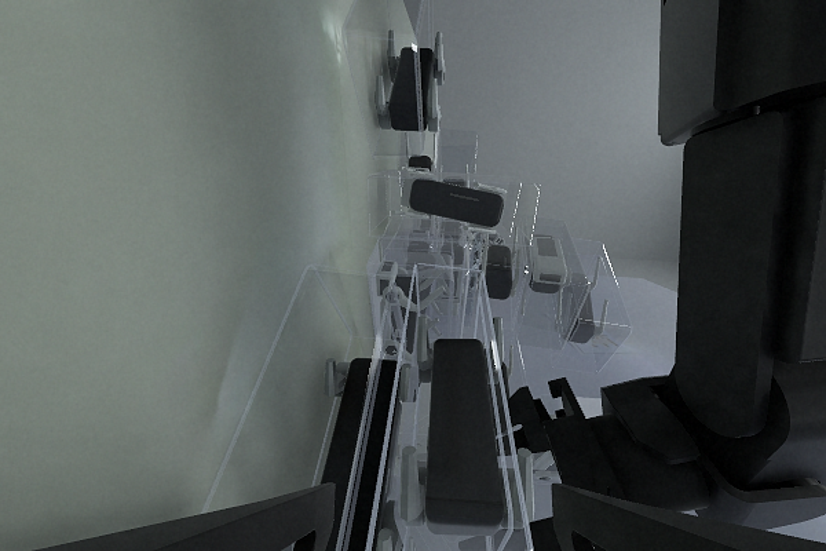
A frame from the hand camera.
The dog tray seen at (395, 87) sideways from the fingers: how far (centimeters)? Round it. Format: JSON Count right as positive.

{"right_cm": -4}

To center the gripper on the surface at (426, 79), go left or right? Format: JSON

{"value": "left"}

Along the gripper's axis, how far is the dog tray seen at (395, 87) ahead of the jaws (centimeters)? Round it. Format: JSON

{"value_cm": 9}

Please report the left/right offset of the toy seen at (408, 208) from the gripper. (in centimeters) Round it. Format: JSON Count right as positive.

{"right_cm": -3}

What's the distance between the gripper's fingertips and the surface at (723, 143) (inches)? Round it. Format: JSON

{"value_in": 7}

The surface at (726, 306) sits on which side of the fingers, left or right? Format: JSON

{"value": "right"}

